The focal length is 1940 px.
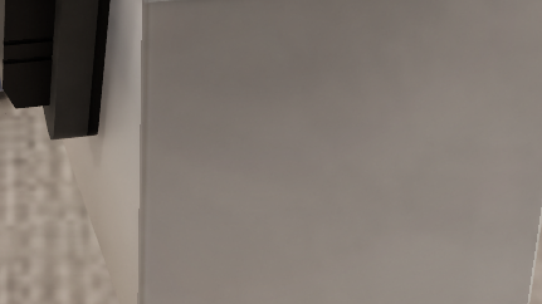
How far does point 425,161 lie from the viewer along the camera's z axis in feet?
0.888

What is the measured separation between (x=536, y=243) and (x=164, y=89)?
2.55 inches

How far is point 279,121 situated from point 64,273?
0.257m

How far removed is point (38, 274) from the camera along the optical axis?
508mm

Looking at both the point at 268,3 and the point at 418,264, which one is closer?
the point at 268,3

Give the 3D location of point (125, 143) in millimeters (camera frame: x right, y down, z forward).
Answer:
(-20, -1, 268)

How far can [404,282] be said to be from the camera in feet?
0.924

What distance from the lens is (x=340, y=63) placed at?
25.8 centimetres

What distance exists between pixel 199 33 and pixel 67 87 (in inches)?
1.32

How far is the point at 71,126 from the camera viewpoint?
0.931 feet

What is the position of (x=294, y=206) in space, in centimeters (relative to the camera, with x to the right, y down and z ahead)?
(0.3, 0.8, 26.9)

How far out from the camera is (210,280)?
0.893ft

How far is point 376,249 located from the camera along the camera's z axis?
277 millimetres

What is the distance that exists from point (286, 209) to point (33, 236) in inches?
10.29

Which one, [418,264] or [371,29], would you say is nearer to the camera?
[371,29]

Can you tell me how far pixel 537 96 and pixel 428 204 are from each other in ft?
0.072

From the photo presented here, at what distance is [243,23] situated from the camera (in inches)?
9.88

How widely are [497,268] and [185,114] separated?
0.188 feet

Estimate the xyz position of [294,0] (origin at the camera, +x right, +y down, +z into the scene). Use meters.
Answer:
(0.003, -0.020, 0.251)

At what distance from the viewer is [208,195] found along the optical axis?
10.40 inches
